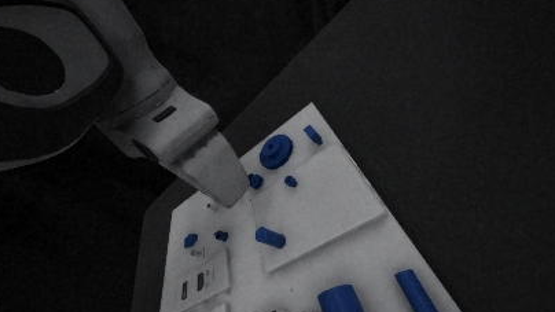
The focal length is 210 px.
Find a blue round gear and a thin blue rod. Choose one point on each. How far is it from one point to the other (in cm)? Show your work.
Blue round gear: pixel (278, 149), depth ≈ 32.8 cm
Thin blue rod: pixel (426, 305), depth ≈ 15.2 cm
Gap across the image ≈ 15.2 cm
Depth gap = 32.8 - 15.2 = 17.6 cm
Total distance = √(gap across the image² + depth gap²) = √(15.2² + 17.6²) = 23.3 cm
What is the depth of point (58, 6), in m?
0.120
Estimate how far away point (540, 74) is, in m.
0.189
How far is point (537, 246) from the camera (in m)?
0.146
